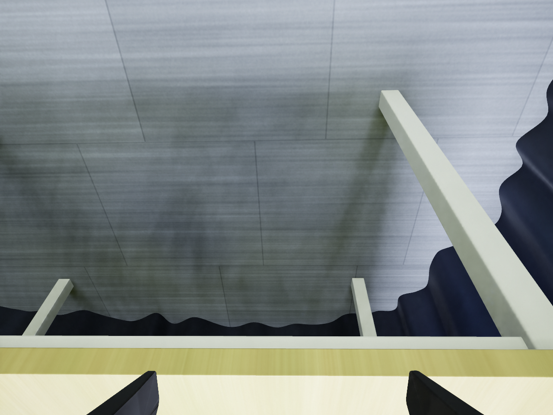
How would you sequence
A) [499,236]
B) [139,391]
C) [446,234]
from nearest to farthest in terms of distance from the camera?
1. [139,391]
2. [499,236]
3. [446,234]

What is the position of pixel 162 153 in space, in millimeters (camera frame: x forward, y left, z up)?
(989, 318, 151)

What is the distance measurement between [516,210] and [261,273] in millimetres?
811

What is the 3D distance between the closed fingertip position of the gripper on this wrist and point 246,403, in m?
0.217

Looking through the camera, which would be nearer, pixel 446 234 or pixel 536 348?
pixel 536 348

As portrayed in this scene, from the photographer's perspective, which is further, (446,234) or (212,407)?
(446,234)

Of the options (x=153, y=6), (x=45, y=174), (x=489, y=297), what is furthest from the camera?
(x=45, y=174)

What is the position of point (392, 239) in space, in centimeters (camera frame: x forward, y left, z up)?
(117.2, -38.2, -10.6)

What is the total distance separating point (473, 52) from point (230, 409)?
2.884 ft

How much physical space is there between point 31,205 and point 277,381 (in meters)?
1.138

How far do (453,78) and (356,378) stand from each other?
2.639ft

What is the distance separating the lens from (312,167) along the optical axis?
1.008m

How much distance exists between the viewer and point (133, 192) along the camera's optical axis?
1073 millimetres

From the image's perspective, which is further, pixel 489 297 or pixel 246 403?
pixel 489 297

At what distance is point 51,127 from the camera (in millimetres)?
947

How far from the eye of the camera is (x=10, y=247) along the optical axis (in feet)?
4.033

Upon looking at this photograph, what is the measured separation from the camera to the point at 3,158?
1009 millimetres

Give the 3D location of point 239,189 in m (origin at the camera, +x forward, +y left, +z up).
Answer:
(1.061, 0.109, 0.052)

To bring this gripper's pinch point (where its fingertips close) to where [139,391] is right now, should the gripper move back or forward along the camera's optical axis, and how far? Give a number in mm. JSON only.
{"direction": "back", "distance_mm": 17}

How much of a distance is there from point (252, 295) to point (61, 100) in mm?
889

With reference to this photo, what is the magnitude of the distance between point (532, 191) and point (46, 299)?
1.563 metres

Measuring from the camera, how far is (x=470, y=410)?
0.096m

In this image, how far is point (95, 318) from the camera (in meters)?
1.437

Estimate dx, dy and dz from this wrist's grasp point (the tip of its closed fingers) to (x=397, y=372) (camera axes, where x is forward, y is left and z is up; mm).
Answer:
(155, -94, -68)

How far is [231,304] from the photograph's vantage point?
1401mm

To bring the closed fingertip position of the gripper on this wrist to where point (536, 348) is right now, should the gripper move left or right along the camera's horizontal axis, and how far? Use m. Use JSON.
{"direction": "right", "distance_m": 0.241}

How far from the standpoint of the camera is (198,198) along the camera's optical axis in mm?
1083
